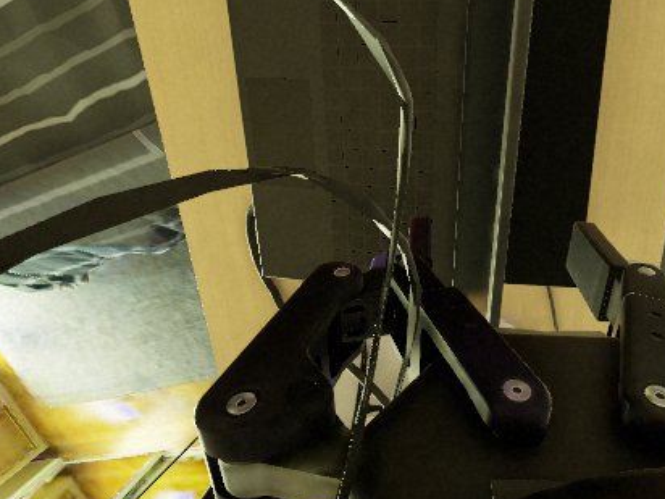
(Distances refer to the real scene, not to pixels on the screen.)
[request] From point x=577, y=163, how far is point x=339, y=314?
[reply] Close to 341 millimetres.
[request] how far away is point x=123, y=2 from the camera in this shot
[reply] Its depth is about 1184 millimetres.
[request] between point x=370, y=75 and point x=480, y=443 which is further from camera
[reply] Point x=370, y=75, I'd say.
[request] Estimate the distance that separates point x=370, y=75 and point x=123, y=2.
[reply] Estimated: 1079 millimetres.
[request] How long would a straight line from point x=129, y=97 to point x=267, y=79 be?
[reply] Approximately 1040 millimetres.
